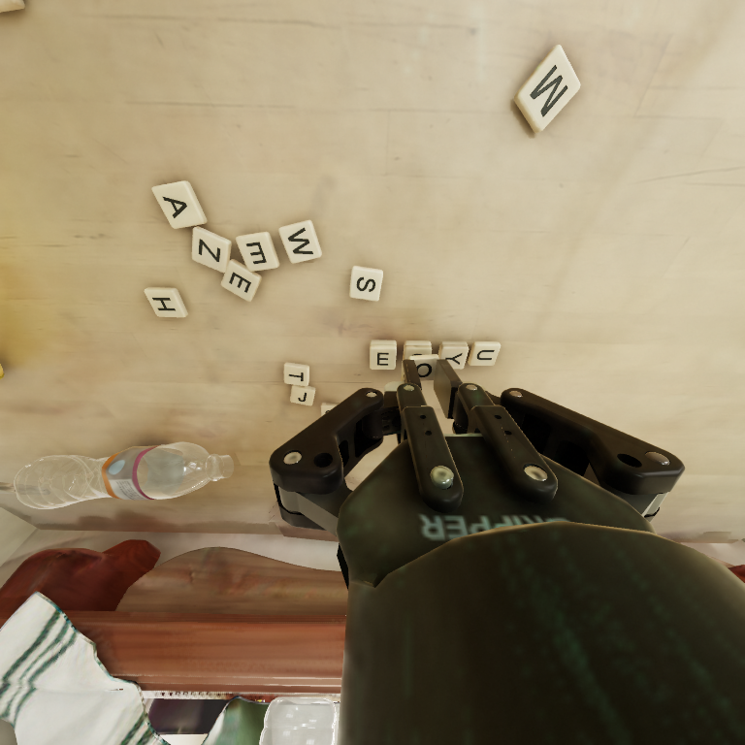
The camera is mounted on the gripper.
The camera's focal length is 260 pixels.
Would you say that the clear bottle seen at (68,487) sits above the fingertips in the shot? No.
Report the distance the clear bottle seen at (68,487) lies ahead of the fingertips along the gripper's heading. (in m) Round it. The clear bottle seen at (68,487) is 0.02 m ahead.
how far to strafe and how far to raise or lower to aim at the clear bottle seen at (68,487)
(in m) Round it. Shift 0.32 m to the left and 0.13 m down.
